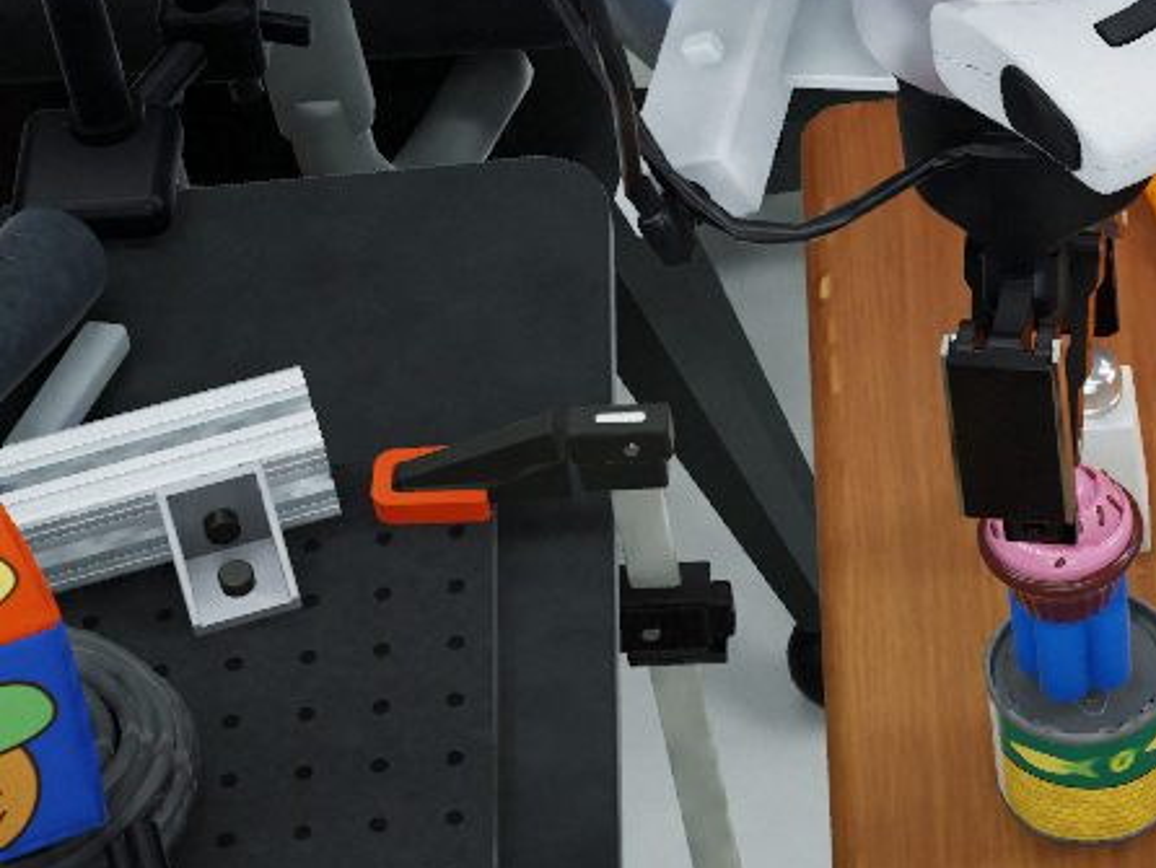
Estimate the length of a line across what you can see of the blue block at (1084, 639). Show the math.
Real size: about 3.9 cm
Opposite edges: (1013, 648), (1129, 634)
Size in the image = sqrt((1129 - 1013)^2 + (648 - 634)^2) = 117 px
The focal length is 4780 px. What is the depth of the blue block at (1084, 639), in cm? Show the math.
Distance = focal length * real size / size in the image = 4780 * 3.9 / 117 = 159.3 cm
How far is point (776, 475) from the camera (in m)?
2.55
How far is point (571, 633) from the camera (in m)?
1.65
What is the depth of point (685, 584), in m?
1.72
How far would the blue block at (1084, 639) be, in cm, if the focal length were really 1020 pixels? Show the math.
Distance = focal length * real size / size in the image = 1020 * 3.9 / 117 = 34.0 cm
